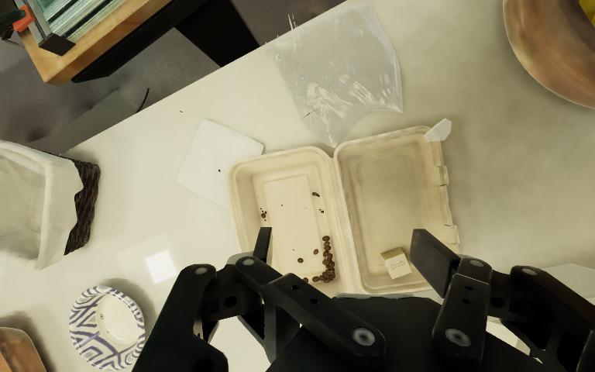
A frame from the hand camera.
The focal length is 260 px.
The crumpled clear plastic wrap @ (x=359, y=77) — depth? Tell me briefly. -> 367 millimetres or so.
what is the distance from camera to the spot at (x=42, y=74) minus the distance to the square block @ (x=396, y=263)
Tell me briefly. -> About 123 millimetres.
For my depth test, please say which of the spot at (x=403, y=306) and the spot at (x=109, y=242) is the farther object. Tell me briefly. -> The spot at (x=109, y=242), it's more distant.
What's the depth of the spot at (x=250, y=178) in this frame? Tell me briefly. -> About 424 millimetres from the camera.
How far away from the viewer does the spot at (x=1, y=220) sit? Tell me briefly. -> Close to 455 millimetres.
